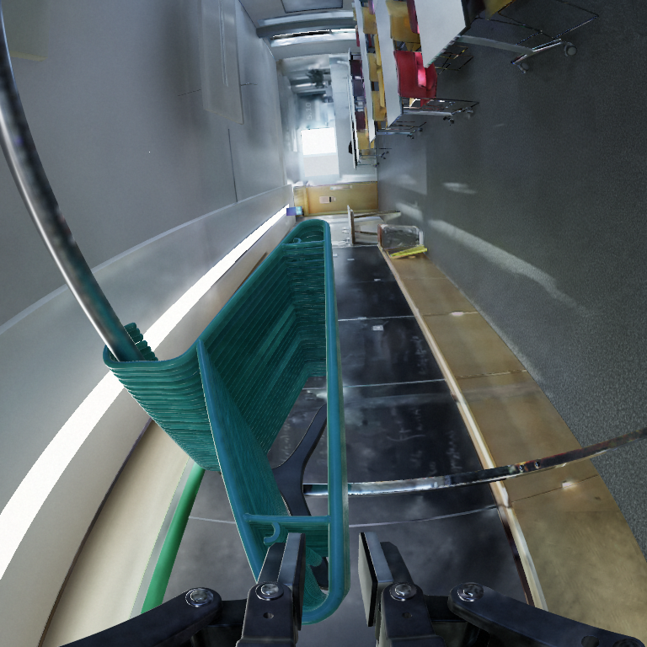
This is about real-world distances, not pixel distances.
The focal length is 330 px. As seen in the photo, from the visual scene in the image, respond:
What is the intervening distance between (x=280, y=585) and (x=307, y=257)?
0.350 metres

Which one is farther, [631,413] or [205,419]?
[631,413]

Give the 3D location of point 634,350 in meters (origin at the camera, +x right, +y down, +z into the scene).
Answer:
(1.447, 0.123, 1.022)

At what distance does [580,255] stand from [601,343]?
50.4 centimetres

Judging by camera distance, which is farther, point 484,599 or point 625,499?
point 625,499

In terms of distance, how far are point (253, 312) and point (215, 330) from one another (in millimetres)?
65

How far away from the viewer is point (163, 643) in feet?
0.135

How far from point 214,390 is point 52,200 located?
7.85 inches

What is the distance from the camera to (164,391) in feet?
0.922

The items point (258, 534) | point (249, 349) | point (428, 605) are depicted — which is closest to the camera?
point (428, 605)

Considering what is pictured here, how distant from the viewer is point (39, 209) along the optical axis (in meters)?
0.164

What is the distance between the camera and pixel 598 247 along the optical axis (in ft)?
4.065

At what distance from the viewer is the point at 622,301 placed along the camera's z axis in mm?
1096

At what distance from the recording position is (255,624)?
5.2 cm

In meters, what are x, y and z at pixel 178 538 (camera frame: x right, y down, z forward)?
(-0.690, 1.022, 1.207)

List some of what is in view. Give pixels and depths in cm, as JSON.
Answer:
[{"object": "metal clothes rail", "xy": [34, 182], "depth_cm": 15.2}, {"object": "green hanger", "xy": [338, 527], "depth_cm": 15.4}]

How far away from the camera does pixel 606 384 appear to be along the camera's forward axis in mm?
1229

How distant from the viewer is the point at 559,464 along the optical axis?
51.8 centimetres
